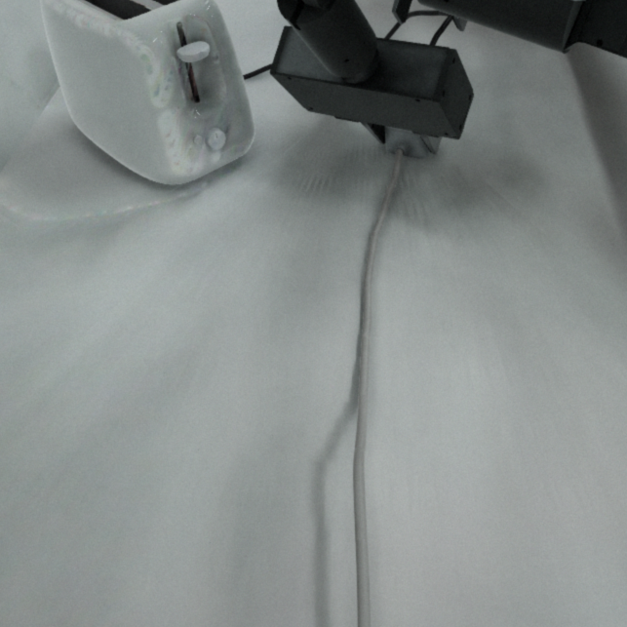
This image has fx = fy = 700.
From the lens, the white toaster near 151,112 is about 66.0 cm away.
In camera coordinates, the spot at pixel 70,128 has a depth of 85.4 cm.
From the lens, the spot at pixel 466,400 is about 49.6 cm away.
